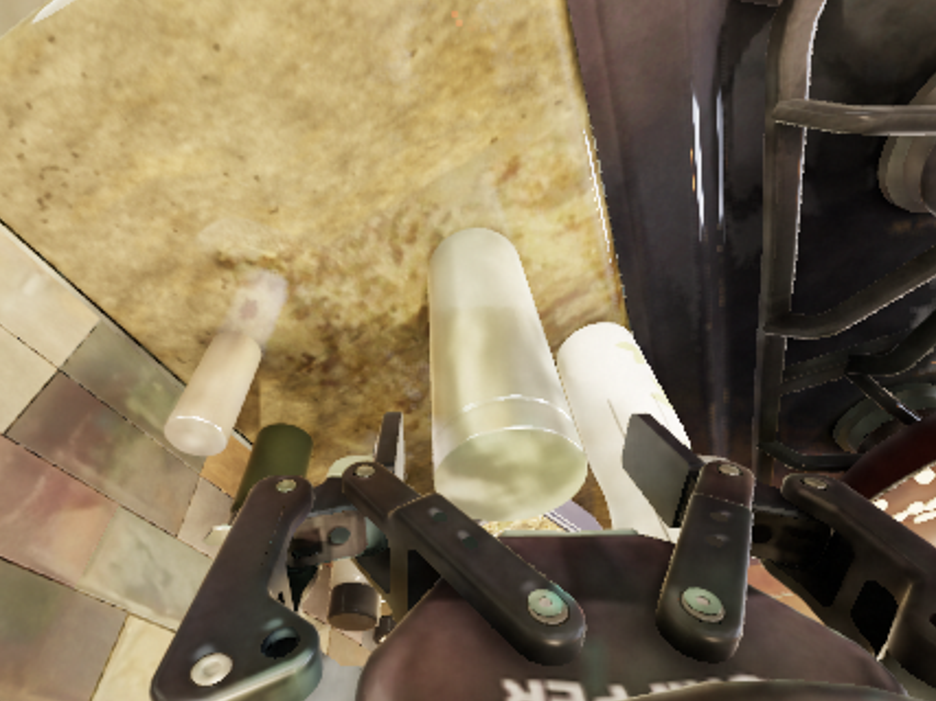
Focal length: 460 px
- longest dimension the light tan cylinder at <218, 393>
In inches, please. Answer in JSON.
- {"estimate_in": 3}
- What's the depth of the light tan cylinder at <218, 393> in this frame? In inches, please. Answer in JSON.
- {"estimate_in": 10}
